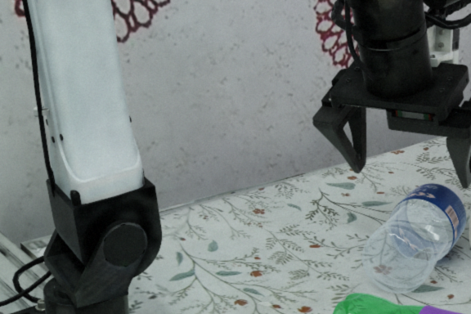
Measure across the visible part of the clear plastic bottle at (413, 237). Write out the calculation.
Actual span ≈ 5.7 cm
Endpoints: (389, 217), (439, 259)
Span in pixels = √((439 - 389)² + (259 - 217)²) = 65 px
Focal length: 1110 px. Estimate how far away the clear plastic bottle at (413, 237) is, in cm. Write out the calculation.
Depth = focal length · actual span / span in pixels = 1110 · 5.7 / 65 = 97.3 cm
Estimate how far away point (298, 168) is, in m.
1.342
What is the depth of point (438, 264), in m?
1.027
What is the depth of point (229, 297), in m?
0.972
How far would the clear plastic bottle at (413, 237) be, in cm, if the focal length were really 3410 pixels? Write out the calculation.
Depth = focal length · actual span / span in pixels = 3410 · 5.7 / 65 = 299.0 cm
